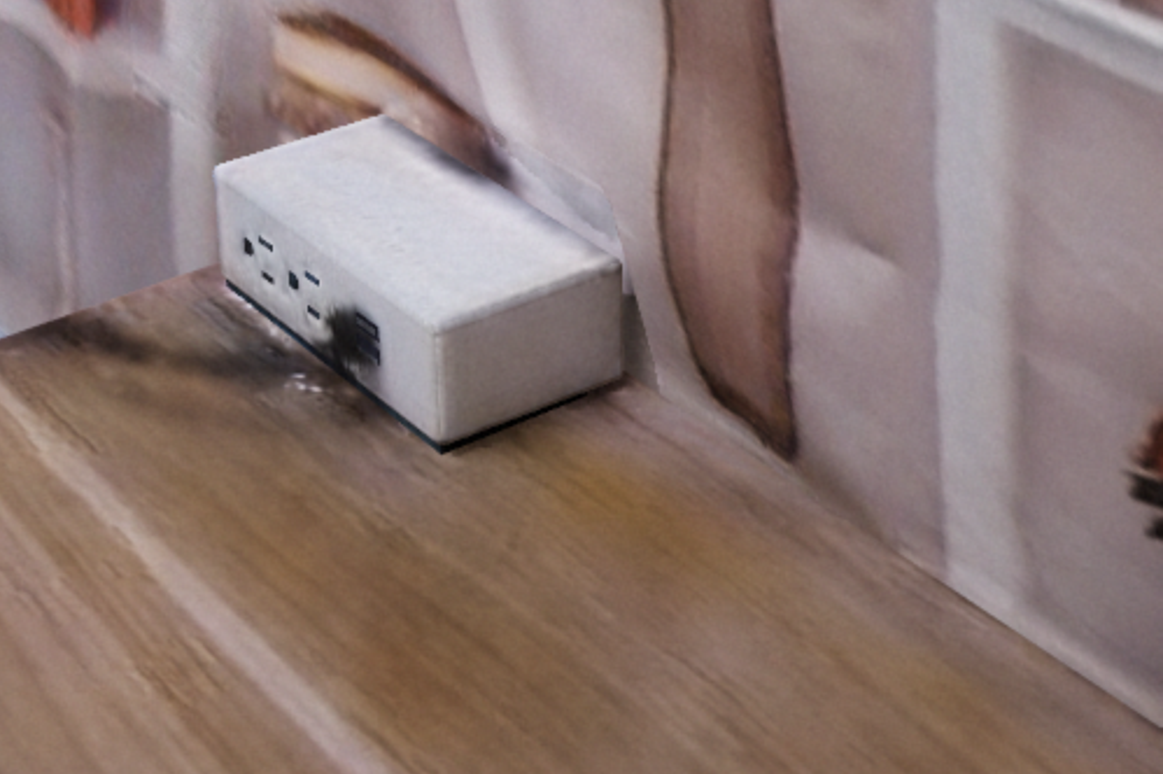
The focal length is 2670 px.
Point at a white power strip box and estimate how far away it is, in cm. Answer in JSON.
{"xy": [423, 332], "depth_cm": 81.4}
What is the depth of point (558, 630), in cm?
74.2
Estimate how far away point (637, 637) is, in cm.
73.6
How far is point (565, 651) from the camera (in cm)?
73.3
